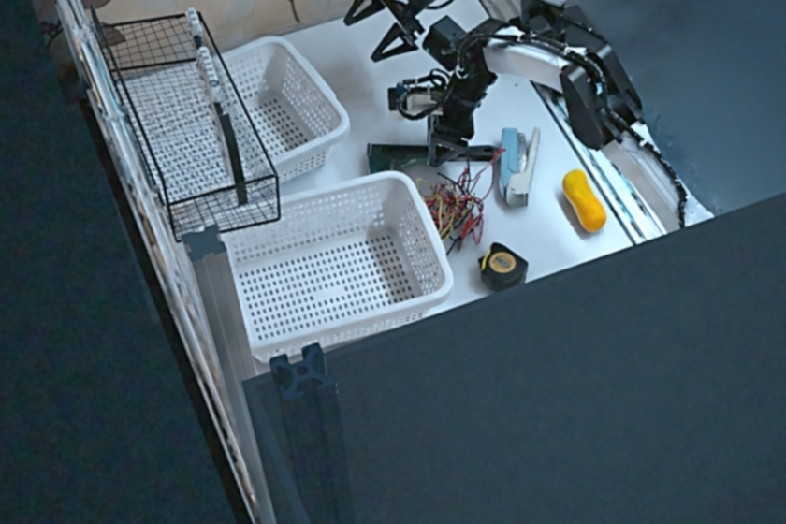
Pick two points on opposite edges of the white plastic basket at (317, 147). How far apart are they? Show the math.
Actual size ≈ 25.1 cm
Opposite edges: (263, 37), (320, 167)
Apparent size = √((320 - 263)² + (167 - 37)²) = 142 px
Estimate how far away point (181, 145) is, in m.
2.354
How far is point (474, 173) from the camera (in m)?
2.337
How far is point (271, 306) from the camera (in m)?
2.168
